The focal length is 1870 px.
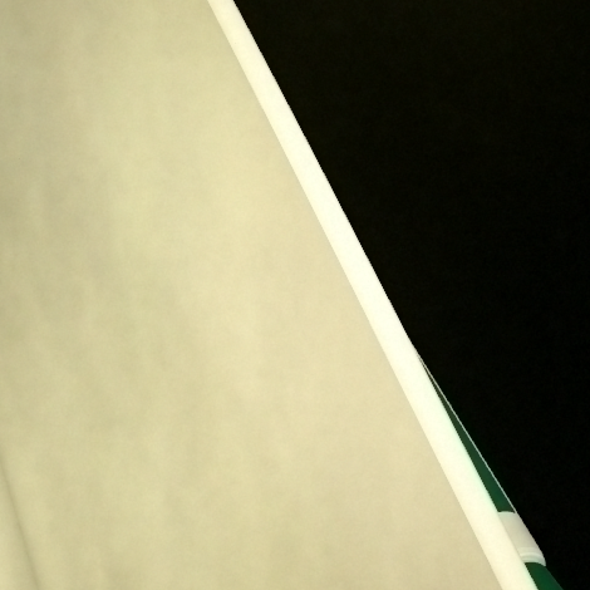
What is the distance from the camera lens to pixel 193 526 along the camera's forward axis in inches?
11.37

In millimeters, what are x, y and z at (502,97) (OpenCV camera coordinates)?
(61, -58, 549)

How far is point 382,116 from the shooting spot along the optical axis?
1.750 ft

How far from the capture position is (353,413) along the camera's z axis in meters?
0.23

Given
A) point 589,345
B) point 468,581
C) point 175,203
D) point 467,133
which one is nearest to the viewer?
point 468,581

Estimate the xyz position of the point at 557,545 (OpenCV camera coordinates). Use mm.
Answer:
(60, 57, 422)

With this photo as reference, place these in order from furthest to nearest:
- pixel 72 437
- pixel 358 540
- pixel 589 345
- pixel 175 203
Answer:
pixel 589 345 → pixel 72 437 → pixel 175 203 → pixel 358 540

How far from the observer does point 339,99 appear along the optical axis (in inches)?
21.12

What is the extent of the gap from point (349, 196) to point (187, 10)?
229 mm

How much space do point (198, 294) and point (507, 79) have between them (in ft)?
0.96

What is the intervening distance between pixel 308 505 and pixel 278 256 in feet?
0.11

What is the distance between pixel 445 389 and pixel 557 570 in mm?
58

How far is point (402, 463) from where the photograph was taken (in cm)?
21.8

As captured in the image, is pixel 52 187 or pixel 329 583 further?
pixel 52 187

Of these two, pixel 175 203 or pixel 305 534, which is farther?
pixel 175 203

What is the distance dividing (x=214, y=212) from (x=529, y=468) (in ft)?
0.61

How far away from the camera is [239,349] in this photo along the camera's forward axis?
26.6 centimetres

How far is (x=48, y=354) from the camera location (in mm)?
364

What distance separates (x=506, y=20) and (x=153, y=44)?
0.30 meters

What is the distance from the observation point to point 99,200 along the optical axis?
32.5 cm

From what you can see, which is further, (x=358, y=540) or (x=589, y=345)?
(x=589, y=345)

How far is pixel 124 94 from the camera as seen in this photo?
0.31 m

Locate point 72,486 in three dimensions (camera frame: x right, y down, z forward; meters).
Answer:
(-0.042, 0.036, 0.354)
